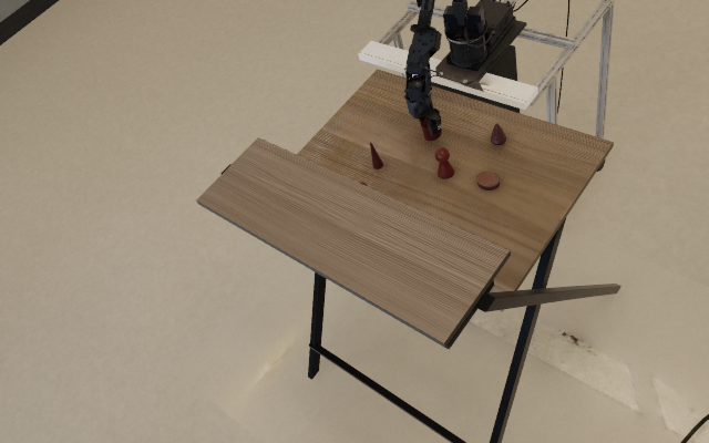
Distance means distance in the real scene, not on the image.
[request] dist the point at 361,285 to the point at 501,148? Round it.
[reply] 0.49 m
[request] How far is the point at 475,292 from me, looking through this camera? Round it.
[reply] 1.03 m
[request] What's farther from the viewpoint: the point at 491,270 or the point at 501,148?
[reply] The point at 501,148
[request] Can you tell how far the point at 490,245 is from the camera? Round it.
[reply] 1.07 m
